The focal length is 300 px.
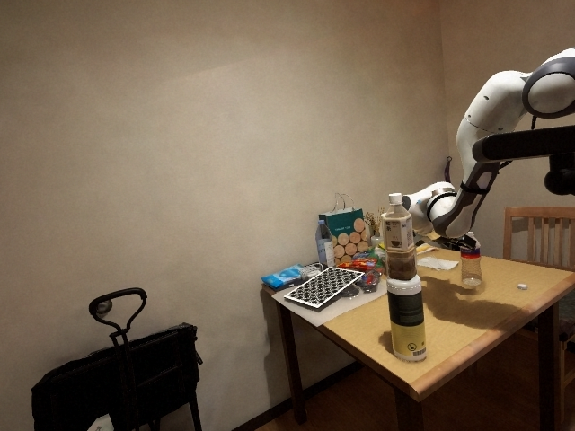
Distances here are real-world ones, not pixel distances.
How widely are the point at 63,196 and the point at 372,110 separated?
1584 mm

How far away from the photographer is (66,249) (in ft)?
3.633

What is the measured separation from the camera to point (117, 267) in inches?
46.82

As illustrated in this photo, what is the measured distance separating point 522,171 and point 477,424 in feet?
4.531

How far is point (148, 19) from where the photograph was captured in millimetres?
1180

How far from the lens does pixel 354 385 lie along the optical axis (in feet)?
5.669

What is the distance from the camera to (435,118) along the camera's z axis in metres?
2.023

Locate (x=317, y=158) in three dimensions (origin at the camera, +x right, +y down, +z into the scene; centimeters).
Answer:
(16.2, -30.8, 160.0)

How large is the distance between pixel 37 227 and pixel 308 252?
116.4 cm

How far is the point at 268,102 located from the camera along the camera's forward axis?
1.443 metres

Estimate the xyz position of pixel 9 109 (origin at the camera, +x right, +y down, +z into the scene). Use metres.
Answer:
(-0.942, -0.358, 1.005)

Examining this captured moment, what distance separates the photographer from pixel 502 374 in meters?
1.640

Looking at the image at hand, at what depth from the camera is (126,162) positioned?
3.865 feet

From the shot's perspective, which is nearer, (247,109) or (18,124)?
(18,124)

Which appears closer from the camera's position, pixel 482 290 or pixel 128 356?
pixel 128 356

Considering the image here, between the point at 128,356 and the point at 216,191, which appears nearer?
the point at 128,356

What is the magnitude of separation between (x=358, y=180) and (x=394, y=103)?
1.821 ft
